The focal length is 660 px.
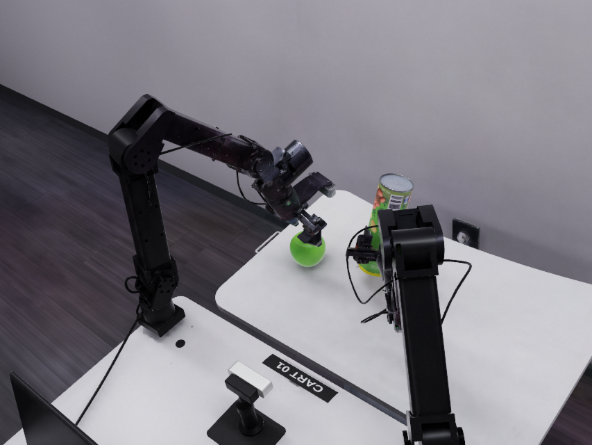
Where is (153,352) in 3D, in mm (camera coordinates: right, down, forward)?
(-269, 246, 1249)

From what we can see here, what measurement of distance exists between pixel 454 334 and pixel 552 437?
0.74 m

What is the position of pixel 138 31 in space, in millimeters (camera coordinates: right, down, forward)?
(-605, -731, 2535)

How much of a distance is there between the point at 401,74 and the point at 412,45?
3.89 inches

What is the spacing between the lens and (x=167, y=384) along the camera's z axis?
3.895 feet

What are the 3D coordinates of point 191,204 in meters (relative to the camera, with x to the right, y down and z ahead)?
(-0.450, -0.079, 2.841)

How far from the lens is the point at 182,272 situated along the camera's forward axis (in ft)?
8.26

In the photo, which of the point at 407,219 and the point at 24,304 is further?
the point at 24,304

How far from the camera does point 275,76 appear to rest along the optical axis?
213.3 cm

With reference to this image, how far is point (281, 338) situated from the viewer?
1.35m

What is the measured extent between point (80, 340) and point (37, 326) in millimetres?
203

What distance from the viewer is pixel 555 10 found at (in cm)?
139.6

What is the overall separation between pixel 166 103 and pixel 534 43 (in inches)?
63.87

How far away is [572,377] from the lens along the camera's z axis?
1190mm

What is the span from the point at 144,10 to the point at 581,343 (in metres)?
1.89

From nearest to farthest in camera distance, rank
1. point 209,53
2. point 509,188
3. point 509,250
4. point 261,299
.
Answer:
point 261,299 → point 509,188 → point 509,250 → point 209,53

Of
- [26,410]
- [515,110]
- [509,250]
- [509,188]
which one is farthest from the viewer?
[509,250]

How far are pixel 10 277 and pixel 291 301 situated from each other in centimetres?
166.4

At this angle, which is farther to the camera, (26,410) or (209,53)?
(209,53)

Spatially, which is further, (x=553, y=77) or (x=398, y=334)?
(x=553, y=77)

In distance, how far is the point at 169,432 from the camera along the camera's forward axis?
1.11 m

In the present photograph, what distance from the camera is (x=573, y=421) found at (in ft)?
6.05

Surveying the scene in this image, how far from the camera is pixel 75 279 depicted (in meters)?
2.57
